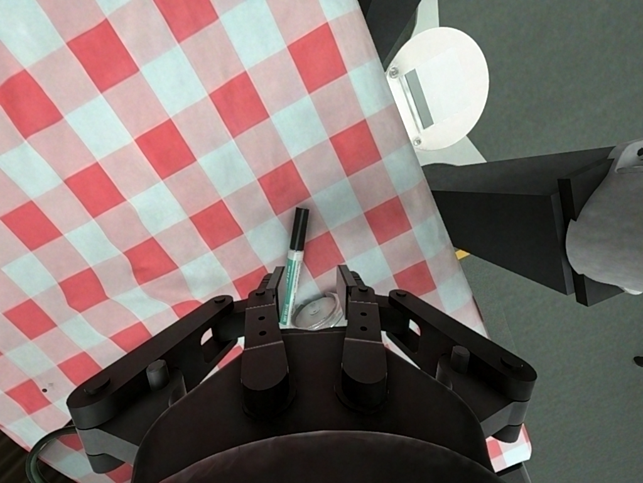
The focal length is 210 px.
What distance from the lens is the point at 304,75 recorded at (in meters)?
0.190

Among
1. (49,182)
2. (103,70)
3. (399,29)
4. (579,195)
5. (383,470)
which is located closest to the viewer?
(383,470)

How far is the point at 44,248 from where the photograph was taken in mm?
220

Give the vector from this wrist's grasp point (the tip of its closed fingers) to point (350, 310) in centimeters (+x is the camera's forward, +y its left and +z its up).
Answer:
(-6.6, -1.9, 0.0)

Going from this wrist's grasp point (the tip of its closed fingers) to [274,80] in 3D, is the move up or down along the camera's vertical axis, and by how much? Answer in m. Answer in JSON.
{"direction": "up", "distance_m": 0.171}

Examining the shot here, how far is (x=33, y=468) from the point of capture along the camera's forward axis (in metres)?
0.173

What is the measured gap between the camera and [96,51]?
0.586 ft

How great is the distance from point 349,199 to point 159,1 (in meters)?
0.223

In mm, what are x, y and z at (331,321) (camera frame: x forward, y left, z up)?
(197, -10, -73)

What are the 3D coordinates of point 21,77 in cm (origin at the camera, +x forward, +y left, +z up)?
(18.0, 25.2, 13.8)

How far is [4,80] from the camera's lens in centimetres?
17.9

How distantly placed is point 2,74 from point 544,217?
551 millimetres

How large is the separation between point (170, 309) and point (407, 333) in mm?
259

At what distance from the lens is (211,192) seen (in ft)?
0.704

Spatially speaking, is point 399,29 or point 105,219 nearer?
point 105,219

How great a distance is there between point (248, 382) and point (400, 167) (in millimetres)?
219

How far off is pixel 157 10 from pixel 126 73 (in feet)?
0.186

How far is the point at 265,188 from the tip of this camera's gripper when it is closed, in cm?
11.2

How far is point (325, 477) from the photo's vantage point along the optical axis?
0.071 feet

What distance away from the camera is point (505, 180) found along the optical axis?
33.4 cm

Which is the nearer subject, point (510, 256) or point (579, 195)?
point (579, 195)

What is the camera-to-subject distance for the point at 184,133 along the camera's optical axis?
198 millimetres

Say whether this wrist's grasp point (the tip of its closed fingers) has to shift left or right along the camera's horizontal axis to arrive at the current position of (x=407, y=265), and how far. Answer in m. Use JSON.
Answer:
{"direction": "right", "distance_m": 0.104}

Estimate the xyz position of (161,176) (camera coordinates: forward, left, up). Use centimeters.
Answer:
(20.7, 15.6, 6.3)

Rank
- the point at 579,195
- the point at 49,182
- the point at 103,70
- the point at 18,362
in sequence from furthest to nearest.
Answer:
1. the point at 18,362
2. the point at 579,195
3. the point at 49,182
4. the point at 103,70

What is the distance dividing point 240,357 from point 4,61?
1.037 feet

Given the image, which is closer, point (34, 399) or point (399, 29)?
point (34, 399)
